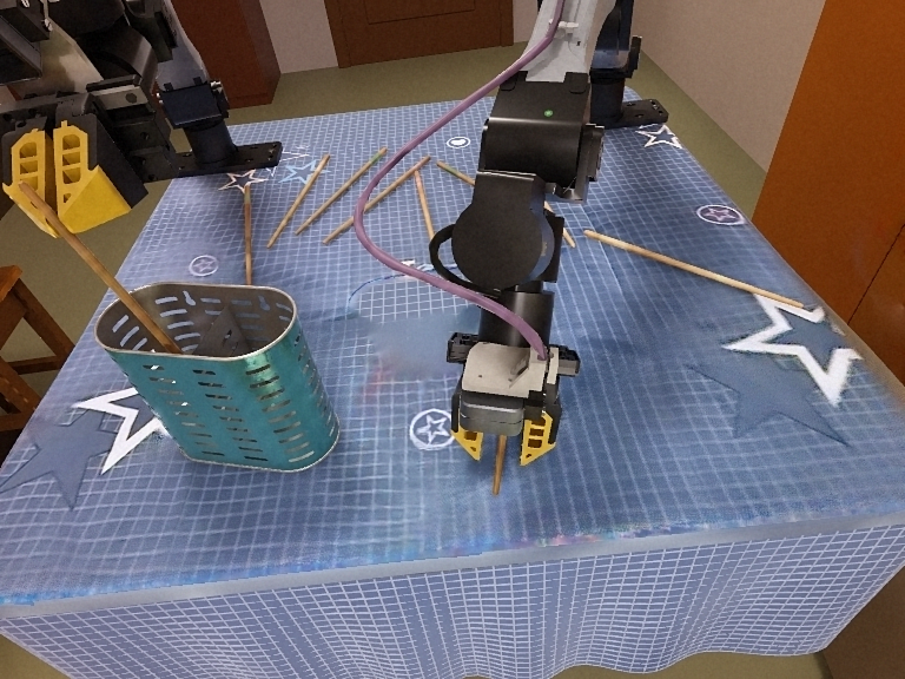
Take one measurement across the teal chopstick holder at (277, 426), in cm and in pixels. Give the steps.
Actual span ≈ 16.7 cm
Opposite edges: (180, 281), (251, 469)
Span in the image = √((251 − 180)² + (469 − 281)²) = 201 px
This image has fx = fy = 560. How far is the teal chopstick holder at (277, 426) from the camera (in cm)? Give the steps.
Depth = focal length × actual span ÷ span in the image = 560 × 16.7 ÷ 201 = 46.5 cm
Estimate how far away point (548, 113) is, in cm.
39.1
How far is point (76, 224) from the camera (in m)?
0.336
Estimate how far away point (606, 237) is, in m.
0.666
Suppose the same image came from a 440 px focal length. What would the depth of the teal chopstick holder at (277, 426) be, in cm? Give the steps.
Depth = focal length × actual span ÷ span in the image = 440 × 16.7 ÷ 201 = 36.6 cm
